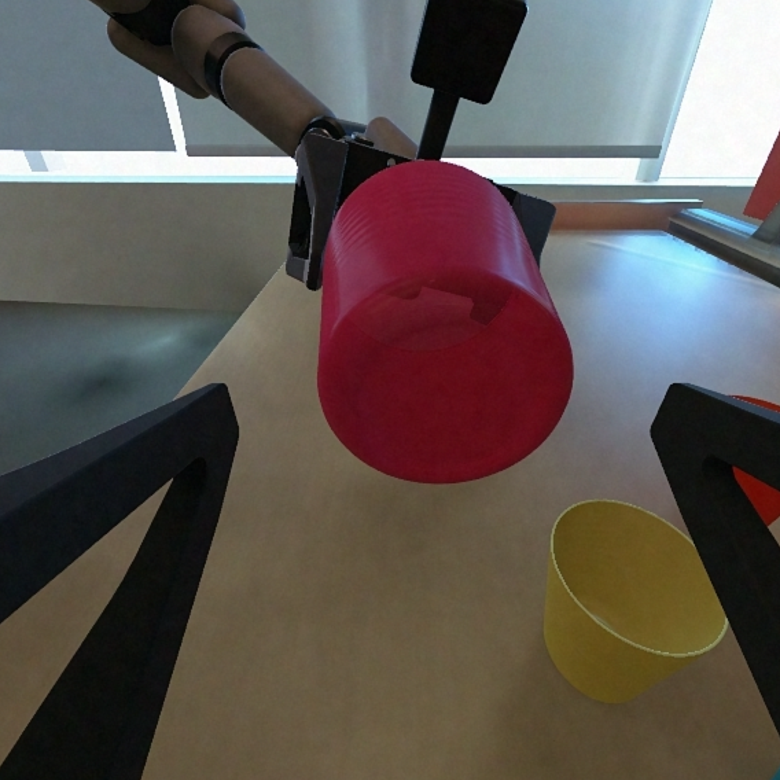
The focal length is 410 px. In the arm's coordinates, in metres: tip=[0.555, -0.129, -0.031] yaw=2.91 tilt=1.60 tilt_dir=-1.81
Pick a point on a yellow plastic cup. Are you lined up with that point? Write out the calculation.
Yellow plastic cup: at (633, 565)
Where the gripper would land, going straight down: (441, 474)
Offset right in the picture ≈ 0.129 m
Offset up in the picture ≈ 0.072 m (measured in the arm's xy plane; from this camera angle, the point appears below the landing spot)
Picture right, in the arm's axes = (cos(yaw), sin(yaw)) = (cos(2.91), sin(2.91)) = (-0.973, 0.230)
Picture up, in the arm's axes = (-sin(yaw), cos(yaw)) = (-0.230, -0.973)
Move = offset right · picture right + offset up · picture up = 0.129 · (-0.973, 0.230) + 0.072 · (-0.230, -0.973) = (-0.142, -0.040) m
Goal = tip + move = (0.555, -0.129) + (-0.142, -0.040) = (0.413, -0.169) m
Length of the move = √((-0.142)² + (-0.040)²) = 0.148 m
Lined up (within 0.02 m)? 0.148 ≥ 0.02, so no
